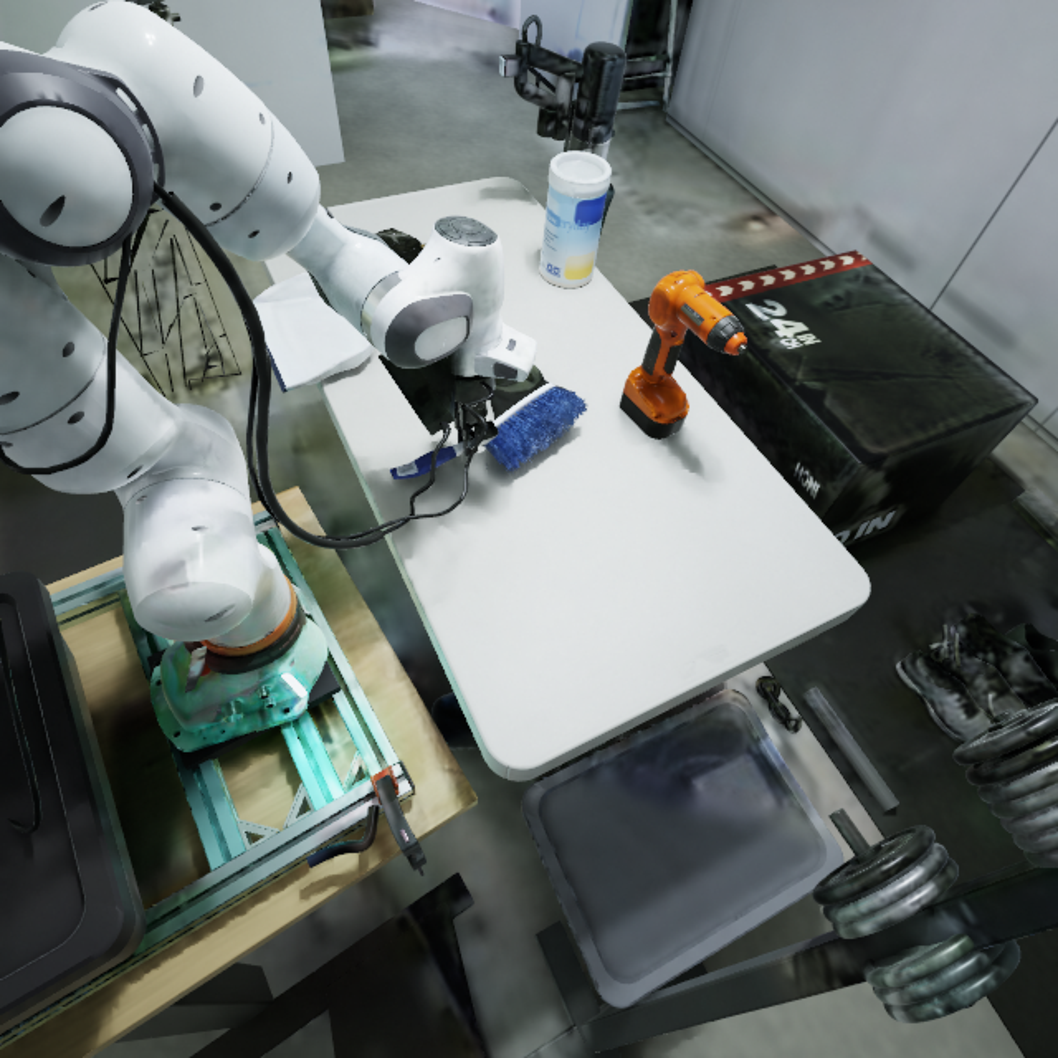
Which is the more faraway one, the weight plates located at (870, 885) or the storage bin located at (630, 847)?
Options: the storage bin | the weight plates
the storage bin
Any idea how wide the storage bin located at (630, 847) is?
Options: 1.08 m | 0.55 m
0.55 m
What's farther from the viewpoint: the training shoe located at (961, 713) or the wipes canister located at (569, 253)?
Options: the training shoe | the wipes canister
the training shoe
Please tell me the depth of the hand drill located at (706, 319) as seen from the camera.
Options: 0.88 m | 1.35 m
0.88 m
